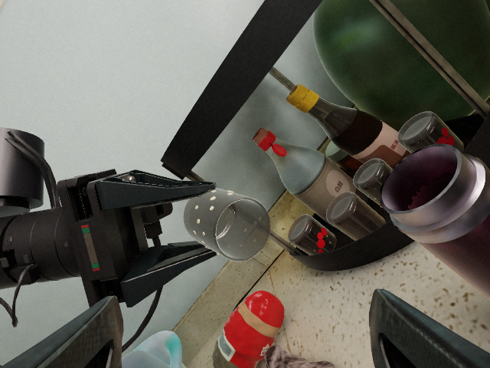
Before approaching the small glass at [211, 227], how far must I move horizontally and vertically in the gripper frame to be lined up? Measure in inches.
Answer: 0.7 inches left, 1.0 inches down
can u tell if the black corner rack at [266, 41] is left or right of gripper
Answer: right
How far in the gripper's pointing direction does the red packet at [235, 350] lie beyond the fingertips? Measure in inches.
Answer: 9.9 inches
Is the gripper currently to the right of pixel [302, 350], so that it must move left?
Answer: no
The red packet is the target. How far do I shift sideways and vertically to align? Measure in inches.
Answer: 0.4 inches left, 13.8 inches down
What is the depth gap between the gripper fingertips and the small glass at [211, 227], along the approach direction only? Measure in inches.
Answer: 3.6 inches
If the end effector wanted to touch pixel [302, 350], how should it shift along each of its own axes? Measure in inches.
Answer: 3.5 inches right, 12.5 inches down, 8.8 inches forward
